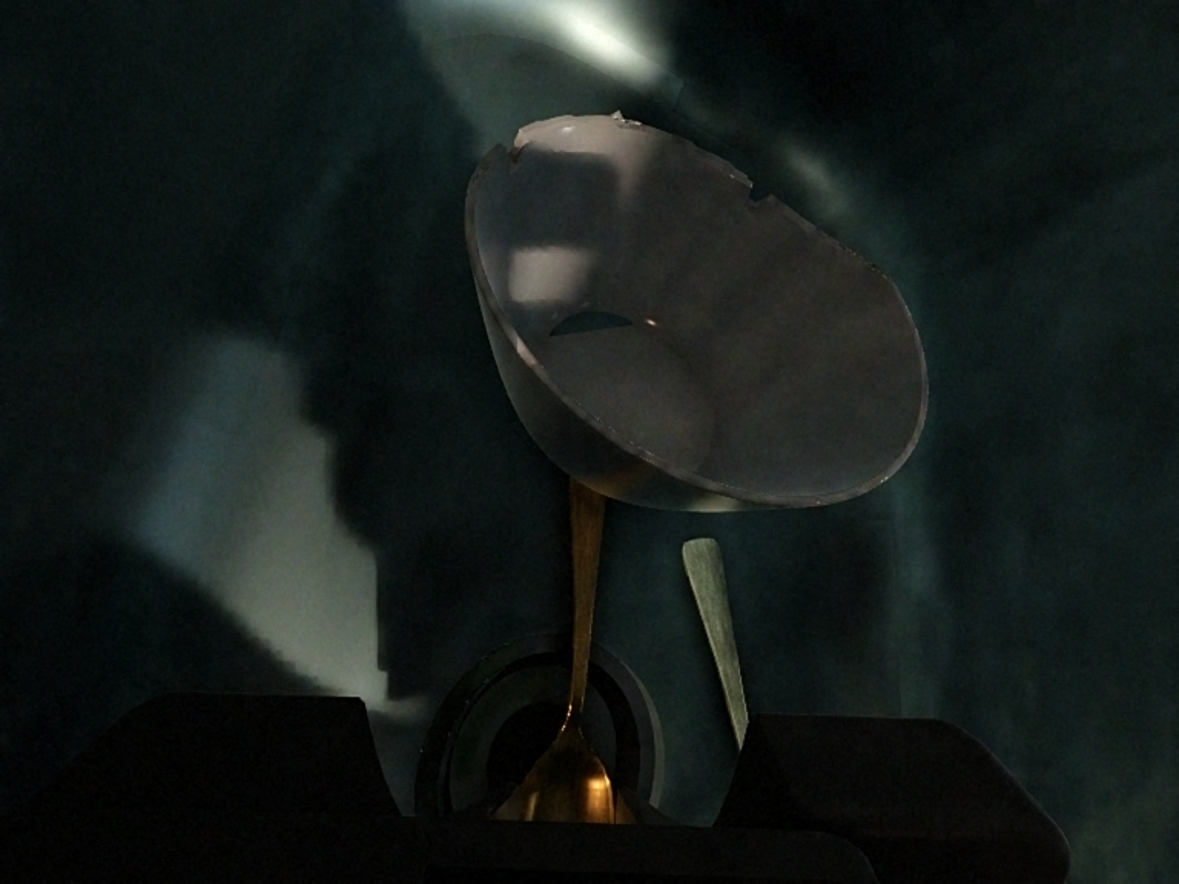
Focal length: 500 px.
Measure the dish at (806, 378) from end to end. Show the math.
Actual span: about 14.3 cm
Edge pixels: (466, 191), (882, 482)
Apparent span = sqrt((882 - 466)^2 + (482 - 191)^2) = 508 px
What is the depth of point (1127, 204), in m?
0.21
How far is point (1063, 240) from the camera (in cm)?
23.0
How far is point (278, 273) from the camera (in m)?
0.17
